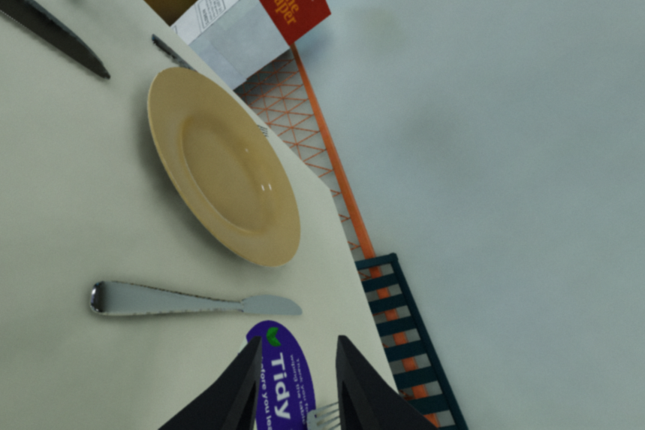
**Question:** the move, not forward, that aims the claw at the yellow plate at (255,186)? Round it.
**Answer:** left: 0.06 m / up: 0.01 m

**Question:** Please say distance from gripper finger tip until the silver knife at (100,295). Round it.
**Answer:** 0.11 m

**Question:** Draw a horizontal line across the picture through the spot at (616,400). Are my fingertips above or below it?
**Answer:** above

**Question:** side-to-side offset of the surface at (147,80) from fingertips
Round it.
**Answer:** left: 0.15 m

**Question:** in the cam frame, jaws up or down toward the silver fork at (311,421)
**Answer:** down

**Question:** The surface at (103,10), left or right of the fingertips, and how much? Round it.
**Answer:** left: 0.18 m

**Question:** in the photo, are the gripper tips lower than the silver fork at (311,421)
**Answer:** no

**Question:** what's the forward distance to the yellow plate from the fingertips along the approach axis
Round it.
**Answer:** 0.26 m

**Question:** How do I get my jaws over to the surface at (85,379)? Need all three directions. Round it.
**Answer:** left: 0.10 m / down: 0.03 m / forward: 0.01 m

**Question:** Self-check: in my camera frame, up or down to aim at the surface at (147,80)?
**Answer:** up

